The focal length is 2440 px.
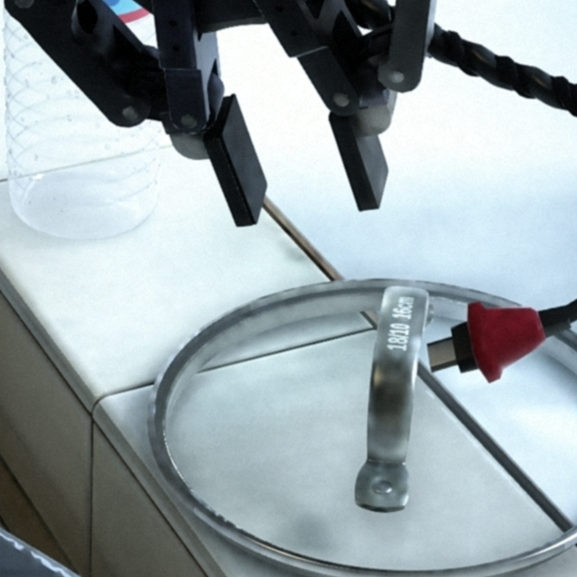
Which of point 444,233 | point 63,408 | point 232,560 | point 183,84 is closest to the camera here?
point 183,84

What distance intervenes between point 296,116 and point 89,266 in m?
0.143

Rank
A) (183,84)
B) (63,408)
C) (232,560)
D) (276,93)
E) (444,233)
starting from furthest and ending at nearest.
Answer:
(276,93)
(444,233)
(63,408)
(232,560)
(183,84)

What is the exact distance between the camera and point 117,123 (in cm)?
74.9

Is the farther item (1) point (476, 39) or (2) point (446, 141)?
(1) point (476, 39)

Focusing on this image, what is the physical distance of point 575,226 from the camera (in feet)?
3.158

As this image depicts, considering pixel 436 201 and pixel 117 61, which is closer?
pixel 117 61

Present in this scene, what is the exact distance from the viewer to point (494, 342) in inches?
23.71

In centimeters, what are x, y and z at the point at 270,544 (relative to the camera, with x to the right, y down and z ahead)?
(-0.6, 8.1, 77.6)

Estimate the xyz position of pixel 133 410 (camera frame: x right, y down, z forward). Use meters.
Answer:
(-0.054, 0.043, 0.852)

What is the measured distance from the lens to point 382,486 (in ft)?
2.584

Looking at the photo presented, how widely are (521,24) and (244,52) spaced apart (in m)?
0.130

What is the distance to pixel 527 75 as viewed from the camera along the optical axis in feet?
2.437

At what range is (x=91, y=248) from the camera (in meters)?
0.940

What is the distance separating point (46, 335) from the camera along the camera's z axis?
893 millimetres

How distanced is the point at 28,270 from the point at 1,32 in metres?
0.196

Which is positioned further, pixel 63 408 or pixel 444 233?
pixel 444 233

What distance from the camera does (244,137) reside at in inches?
30.26

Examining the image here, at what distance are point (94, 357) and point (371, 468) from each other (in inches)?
5.22

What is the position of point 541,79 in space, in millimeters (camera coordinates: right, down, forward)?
(77, -63, 740)

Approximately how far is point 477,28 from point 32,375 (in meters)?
0.303

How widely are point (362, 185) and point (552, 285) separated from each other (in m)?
0.193

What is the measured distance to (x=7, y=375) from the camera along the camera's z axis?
939 mm
